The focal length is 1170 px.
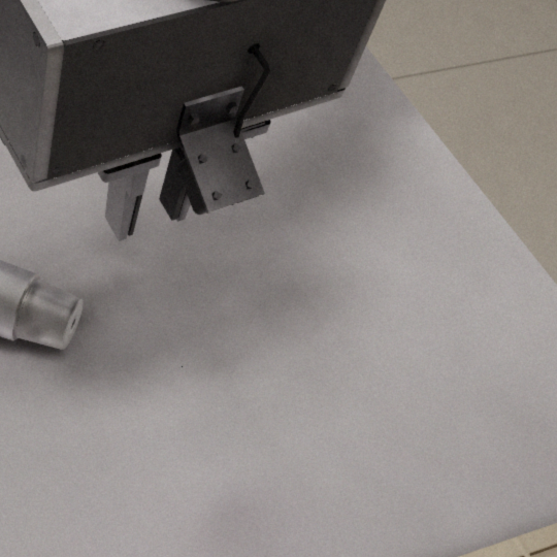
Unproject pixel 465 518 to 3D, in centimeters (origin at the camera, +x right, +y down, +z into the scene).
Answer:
(8.6, 11.0, 53.8)

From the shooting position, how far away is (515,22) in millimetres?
2185

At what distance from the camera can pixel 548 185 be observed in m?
1.878

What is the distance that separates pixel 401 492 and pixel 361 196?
198mm

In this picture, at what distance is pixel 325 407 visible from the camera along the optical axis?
1.861 ft

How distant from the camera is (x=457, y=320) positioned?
0.621m

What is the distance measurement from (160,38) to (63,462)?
0.672ft

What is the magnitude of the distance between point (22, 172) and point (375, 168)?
28.3 cm

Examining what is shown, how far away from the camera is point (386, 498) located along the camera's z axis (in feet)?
1.765

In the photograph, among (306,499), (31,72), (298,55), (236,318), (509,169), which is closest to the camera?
(31,72)

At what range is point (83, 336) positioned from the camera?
572 millimetres

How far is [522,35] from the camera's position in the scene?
2159mm

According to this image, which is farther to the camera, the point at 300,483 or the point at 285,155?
the point at 285,155

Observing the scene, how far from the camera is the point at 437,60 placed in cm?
206.0

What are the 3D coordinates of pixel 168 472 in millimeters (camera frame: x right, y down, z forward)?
(-49, 87, 528)

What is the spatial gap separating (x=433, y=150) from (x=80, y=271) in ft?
0.783

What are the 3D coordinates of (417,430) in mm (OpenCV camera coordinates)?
(67, 74, 567)

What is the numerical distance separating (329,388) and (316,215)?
121 mm

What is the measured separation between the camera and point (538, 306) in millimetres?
638

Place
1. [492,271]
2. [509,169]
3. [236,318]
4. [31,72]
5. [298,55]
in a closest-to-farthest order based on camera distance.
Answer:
[31,72] < [298,55] < [236,318] < [492,271] < [509,169]

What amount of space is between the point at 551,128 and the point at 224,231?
145.1cm

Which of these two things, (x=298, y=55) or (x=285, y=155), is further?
(x=285, y=155)
